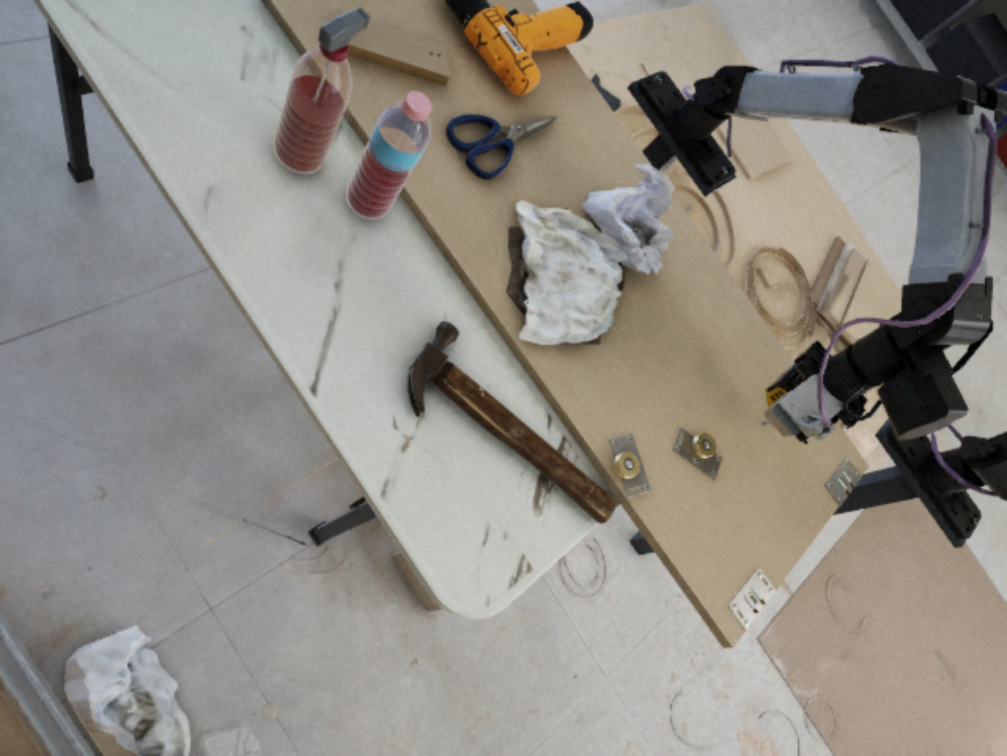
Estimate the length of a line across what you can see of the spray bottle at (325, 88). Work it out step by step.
Real span ≈ 5.8 cm
Opposite edges: (291, 79), (350, 96)
Span in pixels = √((350 − 291)² + (96 − 79)²) = 61 px
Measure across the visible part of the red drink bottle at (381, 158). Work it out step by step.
Real span ≈ 5.1 cm
Opposite edges: (365, 149), (409, 174)
Span in pixels = √((409 − 365)² + (174 − 149)²) = 51 px
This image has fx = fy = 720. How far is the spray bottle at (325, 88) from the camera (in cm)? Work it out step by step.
Depth = focal length × real span / span in pixels = 720 × 5.8 / 61 = 68.5 cm
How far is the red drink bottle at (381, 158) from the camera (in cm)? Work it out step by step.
Depth = focal length × real span / span in pixels = 720 × 5.1 / 51 = 72.0 cm
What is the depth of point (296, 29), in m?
0.863
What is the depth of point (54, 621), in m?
1.190
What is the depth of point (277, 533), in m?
1.391
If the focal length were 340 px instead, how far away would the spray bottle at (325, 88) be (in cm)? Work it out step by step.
Depth = focal length × real span / span in pixels = 340 × 5.8 / 61 = 32.3 cm
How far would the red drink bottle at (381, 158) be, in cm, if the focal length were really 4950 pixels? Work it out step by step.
Depth = focal length × real span / span in pixels = 4950 × 5.1 / 51 = 495.0 cm
